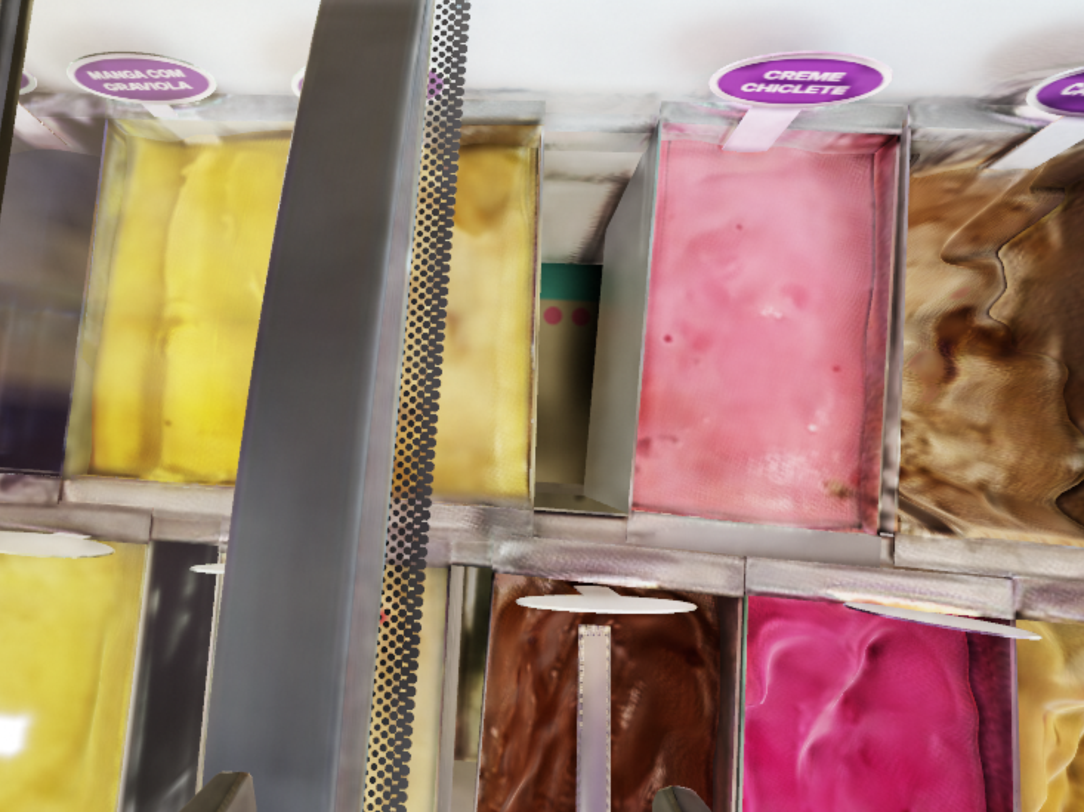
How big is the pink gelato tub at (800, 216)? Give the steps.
Real size ≈ 22.4 cm
Edges: (729, 554), (771, 53)
Size in the image = √((771 - 729)² + (554 - 53)²) = 503 px
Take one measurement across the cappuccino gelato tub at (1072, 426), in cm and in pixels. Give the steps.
Real size ≈ 22.2 cm
Edges: (1018, 578), (1058, 74)
Size in the image = √((1058 - 1018)² + (578 - 74)²) = 506 px
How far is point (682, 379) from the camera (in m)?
0.312
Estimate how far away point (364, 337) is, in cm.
15.7
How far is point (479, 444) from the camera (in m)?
0.317
